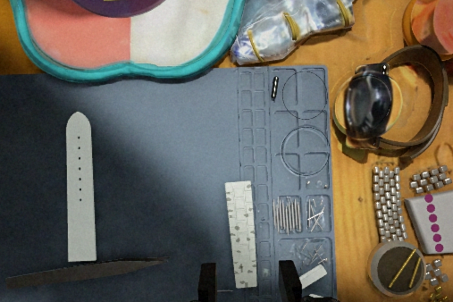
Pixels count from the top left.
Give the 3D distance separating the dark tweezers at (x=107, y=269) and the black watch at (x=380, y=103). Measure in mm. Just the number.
204
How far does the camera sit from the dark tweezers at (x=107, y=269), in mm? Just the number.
228
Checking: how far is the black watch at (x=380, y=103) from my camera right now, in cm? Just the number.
21.3
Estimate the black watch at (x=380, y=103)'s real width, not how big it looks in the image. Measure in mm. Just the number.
67
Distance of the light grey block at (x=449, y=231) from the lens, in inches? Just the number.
9.1
